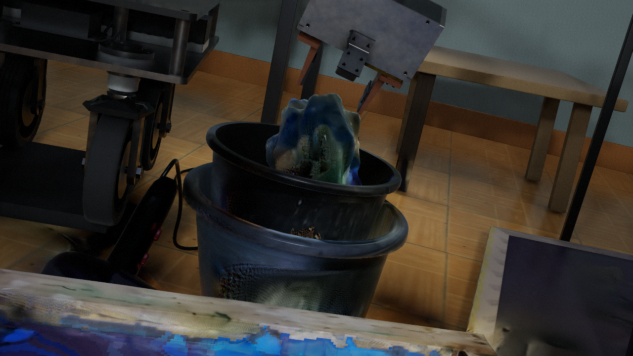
**closer to camera: the low stool @ (538, 81) or the black flex @ (177, 177)? Reply in plain English.**
Out of the low stool @ (538, 81) and the black flex @ (177, 177), closest to the camera is the black flex.

**depth of the point at (270, 45)
Reply in plain English.**
The point at (270, 45) lies at roughly 2.63 metres from the camera.

**At what distance from the camera does the point at (466, 275) appear? Reply in plain English.**
In camera coordinates, the point at (466, 275) has a depth of 1.32 metres.

**In this picture, how far from the camera is the point at (421, 302)? Reply in plain English.**
Along the camera's viewing axis, the point at (421, 302) is 1.17 metres out.

**Of the point at (172, 123) and the point at (377, 187), which is a longer way from the camera? Reply in plain English.**
Seen from the camera, of the point at (172, 123) and the point at (377, 187) the further one is the point at (172, 123).

**Could you estimate how far the point at (135, 84) is from the camera? Reply in plain English.**
The camera sees the point at (135, 84) at a depth of 1.11 metres.

**Report the point-to-point distance between the black flex @ (177, 177) and the low stool @ (538, 81). Reply in plain English.**
The direct distance between the black flex @ (177, 177) and the low stool @ (538, 81) works out to 1.02 metres.

**How much distance separates the camera from the point at (533, 147)? Reply in plain English.**
From where the picture was taken, the point at (533, 147) is about 2.08 metres away.

